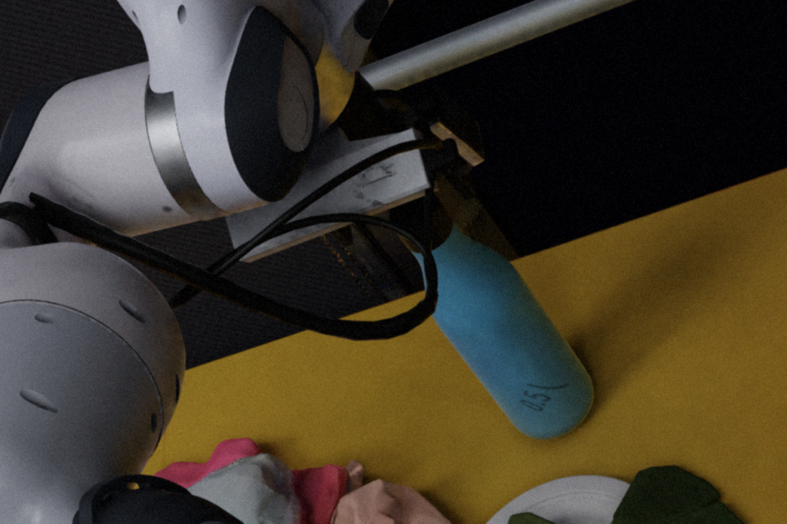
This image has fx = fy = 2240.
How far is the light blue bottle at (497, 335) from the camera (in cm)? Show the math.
True size: about 6.9 cm
Edge pixels: (464, 361), (540, 304)
Size in pixels = sqrt((540 - 464)^2 + (361 - 304)^2) = 95 px
Depth = focal length * true size / size in pixels = 2240 * 6.9 / 95 = 162.7 cm
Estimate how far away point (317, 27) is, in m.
1.344
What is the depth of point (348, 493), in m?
1.719
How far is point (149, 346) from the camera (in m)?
1.057
